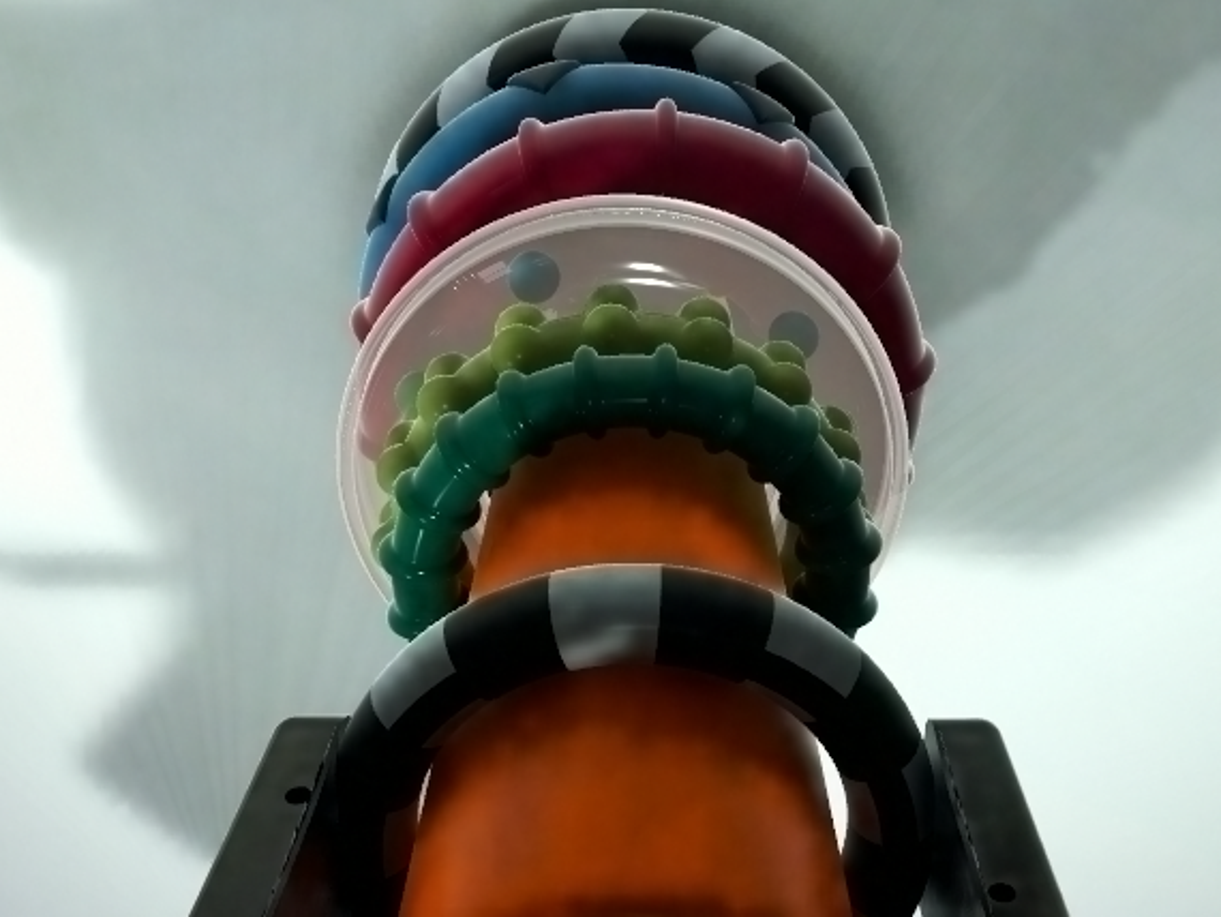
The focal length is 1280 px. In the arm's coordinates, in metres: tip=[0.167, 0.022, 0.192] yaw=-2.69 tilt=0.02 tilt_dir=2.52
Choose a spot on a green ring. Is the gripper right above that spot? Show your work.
Green ring: at (735, 421)
Going straight down, the gripper lands at: (642, 312)
Error right in the image ~ 0.012 m
Error up in the image ~ 0.027 m, after correcting for the viewing angle (in raw pixels, the point is below the landing spot)
Image right, in the arm's axes = (cos(yaw), sin(yaw)) = (cos(-2.69), sin(-2.69)) = (-0.900, -0.436)
Image up, in the arm's axes = (-sin(yaw), cos(yaw)) = (0.436, -0.900)
Move = error right * image right + error up * image up = 0.012 * (-0.900, -0.436) + 0.027 * (0.436, -0.900) = (0.001, -0.030) m
Goal = tip + move = (0.167, 0.022) + (0.001, -0.030) = (0.168, -0.008) m
Distance to move = sqrt(0.001**2 + (-0.030)**2) = 0.030 m
Lined up (within 0.02 m)? 0.030 >= 0.02, so no
